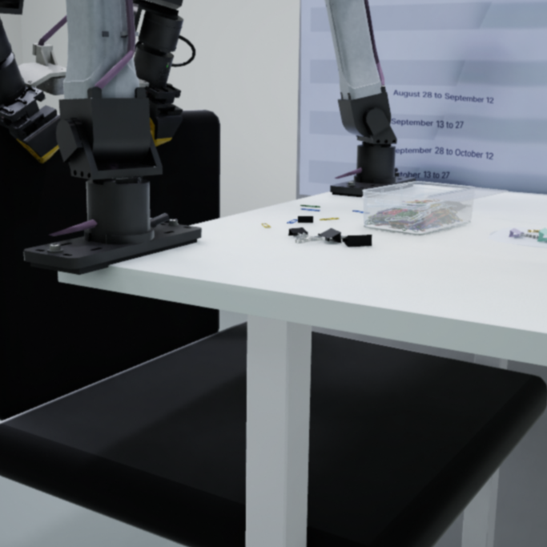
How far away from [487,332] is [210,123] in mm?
902

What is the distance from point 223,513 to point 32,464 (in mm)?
284

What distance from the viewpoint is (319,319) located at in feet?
2.287

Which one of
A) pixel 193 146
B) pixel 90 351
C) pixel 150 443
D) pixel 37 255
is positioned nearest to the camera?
pixel 37 255

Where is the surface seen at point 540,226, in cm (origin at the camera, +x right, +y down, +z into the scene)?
(33.8, -6.0, 105.6)

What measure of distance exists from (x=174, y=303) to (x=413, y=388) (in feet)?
1.409

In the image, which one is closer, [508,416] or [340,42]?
[508,416]

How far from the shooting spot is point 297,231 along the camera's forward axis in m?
0.958

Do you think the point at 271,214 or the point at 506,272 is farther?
the point at 271,214

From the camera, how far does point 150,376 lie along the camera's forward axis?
4.208 ft

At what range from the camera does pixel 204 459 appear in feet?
3.310

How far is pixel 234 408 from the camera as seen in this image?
116.2cm

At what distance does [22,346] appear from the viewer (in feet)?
3.759

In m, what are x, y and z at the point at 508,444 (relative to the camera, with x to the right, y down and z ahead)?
(0.319, 0.232, 1.139)

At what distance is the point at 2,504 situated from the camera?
1.896 metres

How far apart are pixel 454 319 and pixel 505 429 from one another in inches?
21.95

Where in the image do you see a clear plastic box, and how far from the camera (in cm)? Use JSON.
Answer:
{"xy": [420, 207], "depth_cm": 94.1}

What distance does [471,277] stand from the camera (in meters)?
0.773
